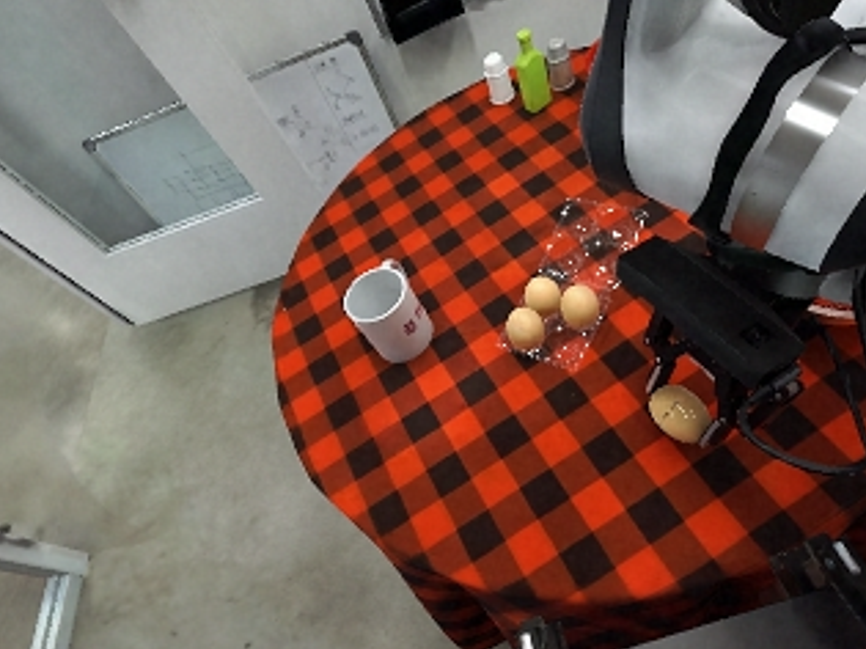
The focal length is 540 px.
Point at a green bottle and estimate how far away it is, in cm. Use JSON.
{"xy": [529, 75], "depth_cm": 84.4}
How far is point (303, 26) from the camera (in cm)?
149.7
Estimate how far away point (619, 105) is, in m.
0.28
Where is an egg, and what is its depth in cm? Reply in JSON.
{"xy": [691, 424], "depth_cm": 49.5}
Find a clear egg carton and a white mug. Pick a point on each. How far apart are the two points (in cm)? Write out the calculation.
Clear egg carton: pixel (581, 248), depth ≈ 69.4 cm
White mug: pixel (386, 295), depth ≈ 71.6 cm
Gap in the image plane ≈ 26.1 cm
Depth gap = 71.6 − 69.4 = 2.2 cm
Straight-line distance = √(gap in the image plane² + depth gap²) = √(26.1² + 2.2²) = 26.2 cm
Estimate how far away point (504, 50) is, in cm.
165.6
